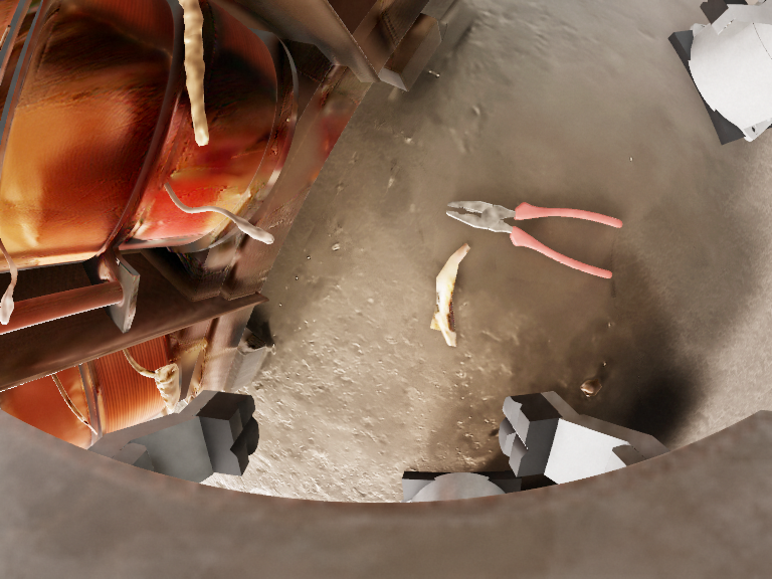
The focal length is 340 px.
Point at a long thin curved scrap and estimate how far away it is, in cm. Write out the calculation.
Location: (445, 310)
Endpoints: (443, 336), (454, 253)
Apparent size = √((454 - 443)² + (336 - 253)²) = 84 px
Real size ≈ 10.1 cm
Depth = focal length · real size / apparent size = 340 · 10.1 / 84 = 40.9 cm
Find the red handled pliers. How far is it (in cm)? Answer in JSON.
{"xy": [488, 209], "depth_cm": 36.3}
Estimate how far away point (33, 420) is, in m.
0.15
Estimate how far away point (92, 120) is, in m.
0.10
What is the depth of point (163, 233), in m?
0.21
